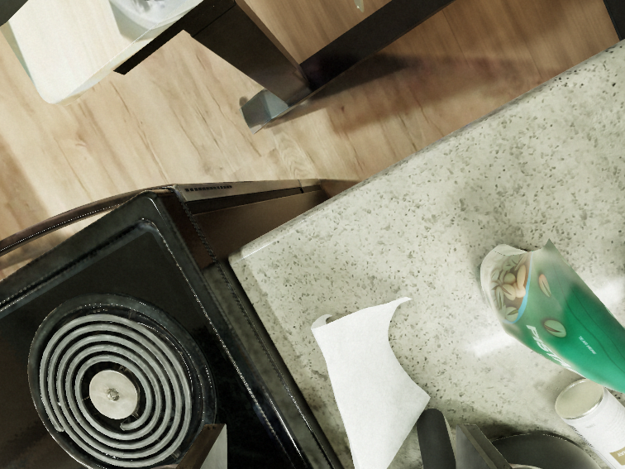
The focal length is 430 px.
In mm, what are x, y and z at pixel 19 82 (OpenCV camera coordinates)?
(-966, -499, 1493)

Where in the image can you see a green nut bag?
(588, 330)

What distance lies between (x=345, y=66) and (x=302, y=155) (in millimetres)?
296

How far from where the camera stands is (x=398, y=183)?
0.447 m

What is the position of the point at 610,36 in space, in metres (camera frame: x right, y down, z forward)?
(0.780, -0.514, 1.139)

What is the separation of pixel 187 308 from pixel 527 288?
32.8cm

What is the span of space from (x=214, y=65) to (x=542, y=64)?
93.7cm

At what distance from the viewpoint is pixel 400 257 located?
1.497 feet

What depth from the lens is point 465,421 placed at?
465mm

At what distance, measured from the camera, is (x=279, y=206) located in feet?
2.626

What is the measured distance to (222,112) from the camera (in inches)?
53.94

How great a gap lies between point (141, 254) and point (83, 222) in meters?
1.224

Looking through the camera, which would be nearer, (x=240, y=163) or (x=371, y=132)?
(x=371, y=132)

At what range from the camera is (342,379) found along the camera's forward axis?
358mm

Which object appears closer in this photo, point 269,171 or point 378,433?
point 378,433

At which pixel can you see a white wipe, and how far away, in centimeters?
(357, 369), 39.2 centimeters

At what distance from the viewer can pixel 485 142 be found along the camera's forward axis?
1.397 feet

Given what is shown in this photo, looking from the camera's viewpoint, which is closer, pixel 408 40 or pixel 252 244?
pixel 252 244

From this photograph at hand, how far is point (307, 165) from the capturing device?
133.9 cm
